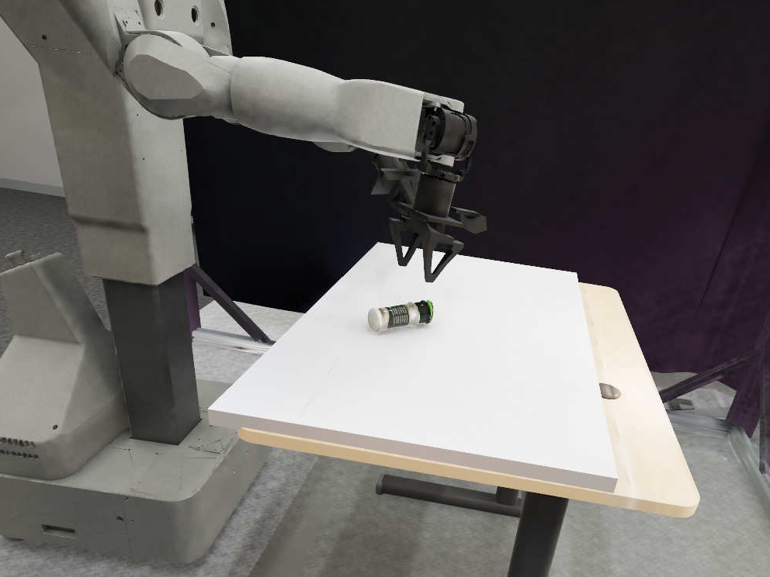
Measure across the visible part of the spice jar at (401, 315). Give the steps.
Actual size ~ 11.2 cm
Endpoints: (367, 321), (433, 310)
Apparent size = sqrt((433 - 367)**2 + (321 - 310)**2) = 67 px
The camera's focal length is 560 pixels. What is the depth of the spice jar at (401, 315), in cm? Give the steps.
Depth = focal length * actual size / apparent size = 560 * 11.2 / 67 = 93.6 cm
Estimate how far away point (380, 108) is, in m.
0.798
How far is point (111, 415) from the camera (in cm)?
133.2
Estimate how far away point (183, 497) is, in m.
1.212
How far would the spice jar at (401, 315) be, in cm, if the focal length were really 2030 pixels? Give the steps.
Depth = focal length * actual size / apparent size = 2030 * 11.2 / 67 = 339.3 cm
